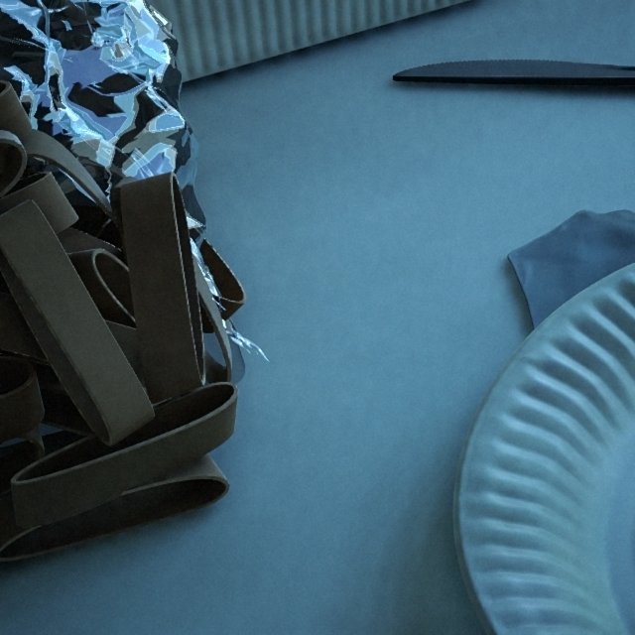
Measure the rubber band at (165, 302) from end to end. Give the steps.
Real span ≈ 5.3 cm
Edges: (149, 176), (178, 394)
Span in pixels = sqrt((178 - 149)^2 + (394 - 176)^2) = 220 px
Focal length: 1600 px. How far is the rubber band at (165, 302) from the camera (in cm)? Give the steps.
Distance = focal length * real span / span in pixels = 1600 * 5.3 / 220 = 38.5 cm
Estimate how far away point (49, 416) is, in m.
0.389
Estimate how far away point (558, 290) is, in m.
0.438
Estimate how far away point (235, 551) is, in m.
0.364
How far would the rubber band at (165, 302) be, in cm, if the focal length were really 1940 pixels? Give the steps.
Distance = focal length * real span / span in pixels = 1940 * 5.3 / 220 = 46.7 cm
